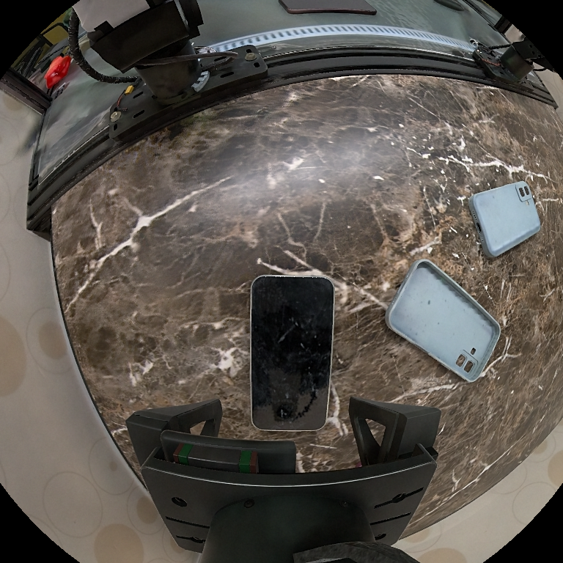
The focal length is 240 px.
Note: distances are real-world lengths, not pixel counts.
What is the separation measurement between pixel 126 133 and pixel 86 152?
0.10m

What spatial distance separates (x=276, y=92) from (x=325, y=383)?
30.4 cm

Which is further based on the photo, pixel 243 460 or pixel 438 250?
pixel 438 250

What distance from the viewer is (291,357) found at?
197mm

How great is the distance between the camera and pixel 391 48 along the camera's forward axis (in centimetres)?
20.3

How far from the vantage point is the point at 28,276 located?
0.21 meters

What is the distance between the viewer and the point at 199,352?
0.21m

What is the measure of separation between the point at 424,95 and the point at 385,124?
0.10 m

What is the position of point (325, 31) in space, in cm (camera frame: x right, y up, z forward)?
(6.2, 35.2, 19.9)

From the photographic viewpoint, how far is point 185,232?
0.685ft

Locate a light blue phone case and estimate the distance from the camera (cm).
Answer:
(416,311), 20.0 cm

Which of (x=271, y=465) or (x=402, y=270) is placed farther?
(x=402, y=270)

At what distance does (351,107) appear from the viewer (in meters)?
0.20

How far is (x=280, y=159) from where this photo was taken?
206mm

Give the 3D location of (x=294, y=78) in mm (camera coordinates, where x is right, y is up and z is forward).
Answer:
(15, 238, 208)

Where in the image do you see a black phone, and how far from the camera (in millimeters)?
[276, 323], 198 millimeters

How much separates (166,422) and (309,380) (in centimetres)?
14.1

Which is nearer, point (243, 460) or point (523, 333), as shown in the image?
point (243, 460)

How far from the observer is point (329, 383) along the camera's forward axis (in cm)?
19.6
